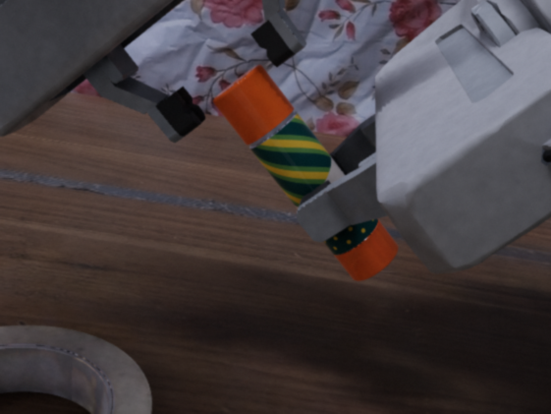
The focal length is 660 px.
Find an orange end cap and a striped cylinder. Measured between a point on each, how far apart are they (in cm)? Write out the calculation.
Orange end cap: pixel (264, 101), depth ≈ 27.8 cm
Striped cylinder: pixel (279, 155), depth ≈ 28.3 cm
Difference in the image plane ≈ 2.3 cm
Depth difference = 28.3 - 27.8 = 0.5 cm
Straight-line distance = √(difference in the image plane² + depth difference²) = √(2.3² + 0.5²) = 2.4 cm
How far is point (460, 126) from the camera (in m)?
0.201
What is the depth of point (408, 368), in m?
0.361
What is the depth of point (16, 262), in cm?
40.5
